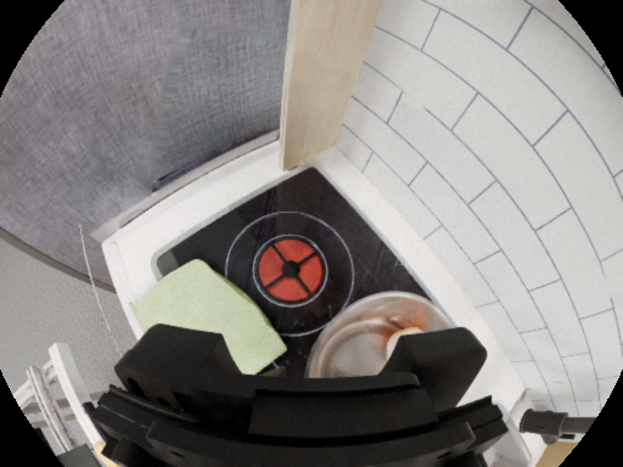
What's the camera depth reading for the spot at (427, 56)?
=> 11.7 centimeters
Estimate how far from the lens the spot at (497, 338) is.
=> 19.1 centimeters
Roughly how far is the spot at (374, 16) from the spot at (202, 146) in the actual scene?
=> 25.9 centimeters
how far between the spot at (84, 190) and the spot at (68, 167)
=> 4.2 centimeters
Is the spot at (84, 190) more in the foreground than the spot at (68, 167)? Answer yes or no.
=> no
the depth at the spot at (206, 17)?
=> 13.8 centimeters
